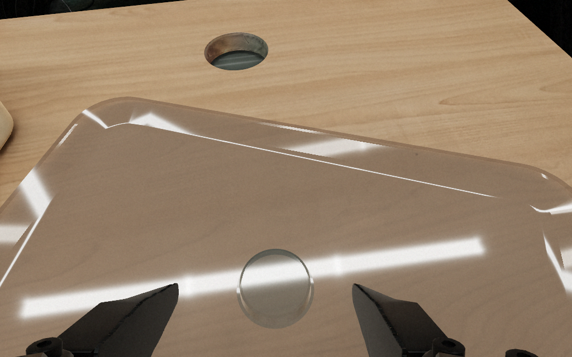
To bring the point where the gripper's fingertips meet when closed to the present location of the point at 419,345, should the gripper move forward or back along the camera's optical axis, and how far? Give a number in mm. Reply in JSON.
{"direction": "back", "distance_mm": 60}

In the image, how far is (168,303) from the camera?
12.7 cm

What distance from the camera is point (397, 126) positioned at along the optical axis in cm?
22.7

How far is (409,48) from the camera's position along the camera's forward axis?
0.906 ft

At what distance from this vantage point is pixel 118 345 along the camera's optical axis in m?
0.089

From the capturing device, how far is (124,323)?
0.304 ft

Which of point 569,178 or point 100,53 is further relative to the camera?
point 100,53

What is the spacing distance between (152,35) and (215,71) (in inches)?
2.85

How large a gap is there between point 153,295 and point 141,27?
255 millimetres

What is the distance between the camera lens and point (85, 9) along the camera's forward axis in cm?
150.6

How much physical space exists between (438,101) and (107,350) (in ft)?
0.766

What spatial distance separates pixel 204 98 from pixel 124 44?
0.095 meters

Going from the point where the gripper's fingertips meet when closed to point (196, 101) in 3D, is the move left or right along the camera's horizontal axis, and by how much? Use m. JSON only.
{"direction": "left", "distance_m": 0.053}

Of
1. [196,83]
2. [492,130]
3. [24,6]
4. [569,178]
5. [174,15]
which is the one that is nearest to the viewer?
[569,178]

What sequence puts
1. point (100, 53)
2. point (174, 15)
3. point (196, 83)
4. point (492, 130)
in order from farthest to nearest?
1. point (174, 15)
2. point (100, 53)
3. point (196, 83)
4. point (492, 130)

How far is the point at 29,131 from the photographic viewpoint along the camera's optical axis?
22.5cm

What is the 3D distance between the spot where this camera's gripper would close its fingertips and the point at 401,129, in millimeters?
140

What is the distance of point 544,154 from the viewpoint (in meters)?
0.213

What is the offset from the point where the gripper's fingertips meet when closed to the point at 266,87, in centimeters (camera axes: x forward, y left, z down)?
(10.8, 0.6, -10.8)

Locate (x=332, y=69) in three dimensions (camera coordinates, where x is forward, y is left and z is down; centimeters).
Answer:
(26.1, -3.4, -8.1)

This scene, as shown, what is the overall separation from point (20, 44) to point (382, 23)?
29.3cm

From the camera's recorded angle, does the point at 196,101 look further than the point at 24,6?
No

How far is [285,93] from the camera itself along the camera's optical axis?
24.6 centimetres

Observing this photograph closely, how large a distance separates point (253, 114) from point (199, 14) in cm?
13.4

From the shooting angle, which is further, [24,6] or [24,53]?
[24,6]

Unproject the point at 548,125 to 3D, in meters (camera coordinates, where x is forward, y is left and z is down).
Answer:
(0.227, -0.168, -0.034)

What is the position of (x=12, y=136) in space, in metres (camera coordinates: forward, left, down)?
(0.222, 0.172, -0.026)
